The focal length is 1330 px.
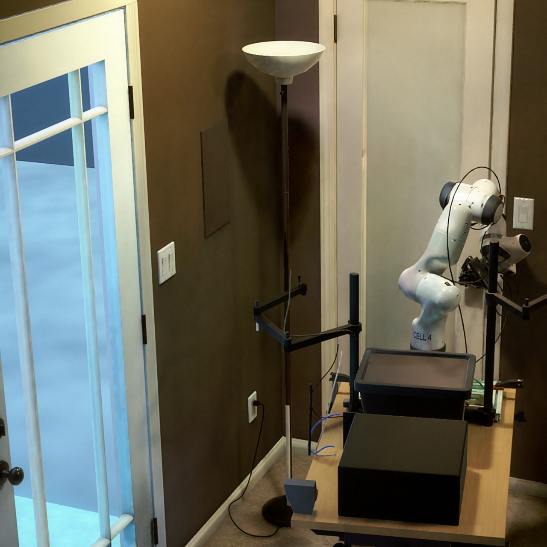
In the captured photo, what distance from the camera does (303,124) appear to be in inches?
201.69

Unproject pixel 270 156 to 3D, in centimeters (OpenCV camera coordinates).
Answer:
(-1.1, -45.4, 514.5)

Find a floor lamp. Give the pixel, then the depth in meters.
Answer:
[286, 59], 4.411 meters

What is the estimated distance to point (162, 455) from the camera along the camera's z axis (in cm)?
455.5

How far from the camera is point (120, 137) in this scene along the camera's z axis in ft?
13.19

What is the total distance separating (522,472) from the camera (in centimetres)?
524.4

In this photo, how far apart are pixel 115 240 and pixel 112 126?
0.35m

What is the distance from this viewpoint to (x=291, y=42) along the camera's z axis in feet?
15.29

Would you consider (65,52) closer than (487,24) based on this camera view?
Yes

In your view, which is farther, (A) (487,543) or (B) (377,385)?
(B) (377,385)

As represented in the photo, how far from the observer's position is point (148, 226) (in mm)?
4224

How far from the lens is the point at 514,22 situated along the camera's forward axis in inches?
184.21

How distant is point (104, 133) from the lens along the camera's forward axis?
3961 millimetres

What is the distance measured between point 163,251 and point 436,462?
3.957ft

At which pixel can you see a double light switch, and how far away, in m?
(169,247), 4.404 m

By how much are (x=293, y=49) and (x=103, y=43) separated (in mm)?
982

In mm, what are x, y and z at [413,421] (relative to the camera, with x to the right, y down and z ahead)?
(419, 442, 3968)

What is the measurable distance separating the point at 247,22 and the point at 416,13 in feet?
2.02
